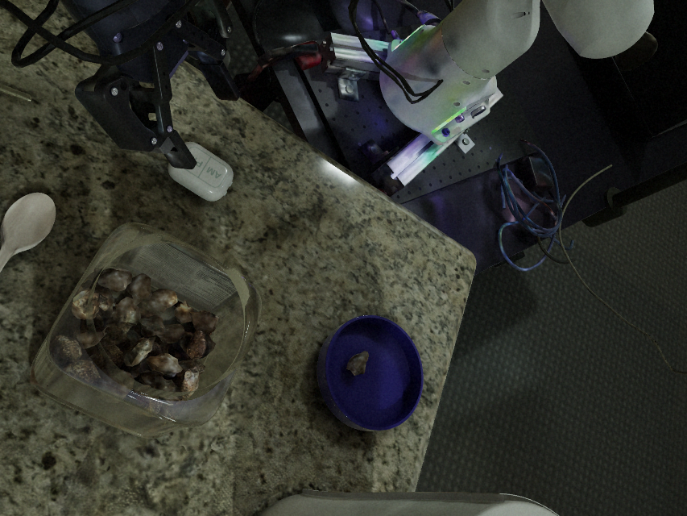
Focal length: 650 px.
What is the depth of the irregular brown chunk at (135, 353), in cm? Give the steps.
Actual size ≈ 2.9 cm
Opposite edges: (124, 362), (154, 340)
Size in the image = √((154 − 124)² + (362 − 340)²) = 37 px
Depth = focal length × actual size / size in the image = 650 × 2.9 / 37 = 50.9 cm
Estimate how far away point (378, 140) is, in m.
1.069
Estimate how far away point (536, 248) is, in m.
2.307
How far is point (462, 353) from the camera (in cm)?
199.6
